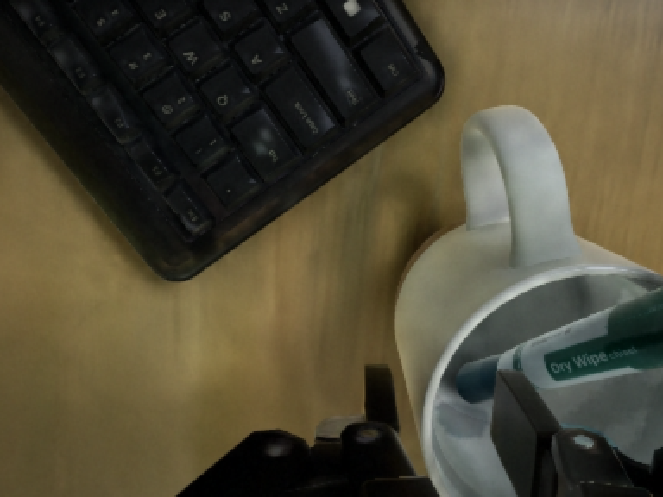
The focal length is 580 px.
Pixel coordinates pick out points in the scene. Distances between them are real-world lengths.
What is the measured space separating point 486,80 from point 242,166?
0.108 m

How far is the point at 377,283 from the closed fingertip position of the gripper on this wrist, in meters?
0.099

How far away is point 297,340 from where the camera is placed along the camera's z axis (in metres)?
0.269

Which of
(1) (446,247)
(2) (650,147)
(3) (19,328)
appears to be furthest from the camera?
(3) (19,328)

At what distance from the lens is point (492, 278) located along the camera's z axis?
157mm

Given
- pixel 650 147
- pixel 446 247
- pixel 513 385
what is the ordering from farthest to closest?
pixel 650 147 > pixel 446 247 > pixel 513 385

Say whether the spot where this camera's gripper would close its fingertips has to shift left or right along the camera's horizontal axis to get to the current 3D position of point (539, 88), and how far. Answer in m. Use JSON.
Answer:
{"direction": "right", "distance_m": 0.057}

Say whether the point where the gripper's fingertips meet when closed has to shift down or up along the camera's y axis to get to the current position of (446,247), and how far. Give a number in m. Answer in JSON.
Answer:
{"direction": "up", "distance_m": 0.044}

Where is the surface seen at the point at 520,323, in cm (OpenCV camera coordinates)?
(8.0, 3.2, 24.3)

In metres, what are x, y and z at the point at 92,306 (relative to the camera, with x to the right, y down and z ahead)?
(-0.107, 0.026, 0.266)

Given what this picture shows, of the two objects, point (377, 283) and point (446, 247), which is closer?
point (446, 247)

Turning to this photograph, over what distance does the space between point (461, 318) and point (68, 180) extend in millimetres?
185

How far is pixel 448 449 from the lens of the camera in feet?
0.599

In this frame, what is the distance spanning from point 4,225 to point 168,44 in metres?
0.112

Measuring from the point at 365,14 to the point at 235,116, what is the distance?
63 mm

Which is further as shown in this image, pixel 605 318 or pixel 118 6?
pixel 118 6

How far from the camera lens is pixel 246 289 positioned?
263mm

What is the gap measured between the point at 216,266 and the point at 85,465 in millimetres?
118

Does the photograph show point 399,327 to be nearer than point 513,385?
No

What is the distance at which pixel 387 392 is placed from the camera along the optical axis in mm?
146

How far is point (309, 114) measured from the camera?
224mm

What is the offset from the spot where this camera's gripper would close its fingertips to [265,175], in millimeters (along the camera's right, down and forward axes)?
(-57, -72, 59)

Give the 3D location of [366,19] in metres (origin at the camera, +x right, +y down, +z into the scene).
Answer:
(0.013, -0.087, 0.220)

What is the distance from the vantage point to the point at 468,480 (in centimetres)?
17.7

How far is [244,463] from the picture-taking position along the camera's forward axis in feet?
0.359

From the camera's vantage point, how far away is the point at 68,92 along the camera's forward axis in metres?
0.221
